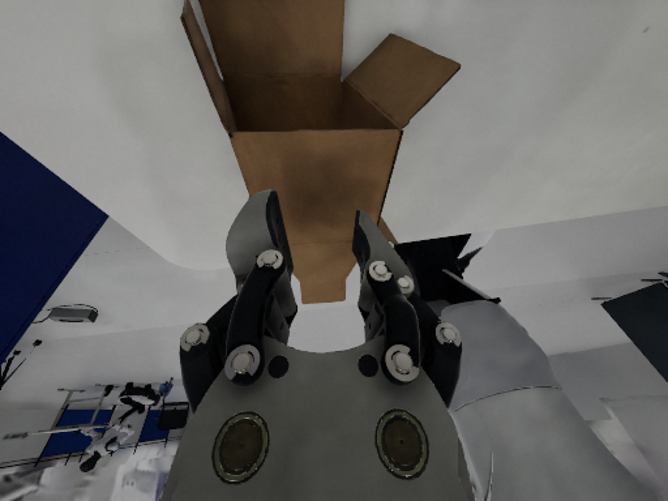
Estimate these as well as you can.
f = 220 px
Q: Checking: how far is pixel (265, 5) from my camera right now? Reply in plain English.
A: About 11.7 cm from the camera.
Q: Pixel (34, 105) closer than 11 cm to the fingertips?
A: Nope
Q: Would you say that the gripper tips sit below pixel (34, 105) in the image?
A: Yep.
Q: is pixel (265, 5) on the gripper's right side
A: Nope
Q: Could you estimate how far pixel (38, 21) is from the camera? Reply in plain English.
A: 11.5 cm, roughly.
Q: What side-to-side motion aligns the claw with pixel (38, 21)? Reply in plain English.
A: About 14.7 cm to the left.
